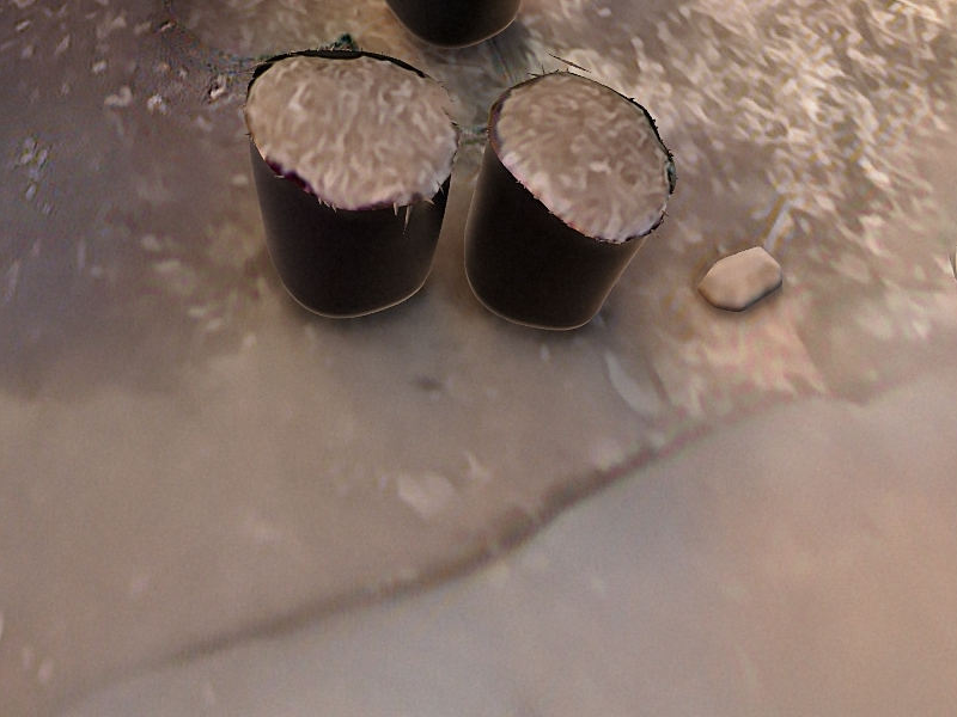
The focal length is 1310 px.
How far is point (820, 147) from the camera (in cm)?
76.3
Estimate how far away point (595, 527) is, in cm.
61.1
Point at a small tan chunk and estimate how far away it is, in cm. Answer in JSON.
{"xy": [731, 289], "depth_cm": 69.3}
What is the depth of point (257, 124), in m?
0.59
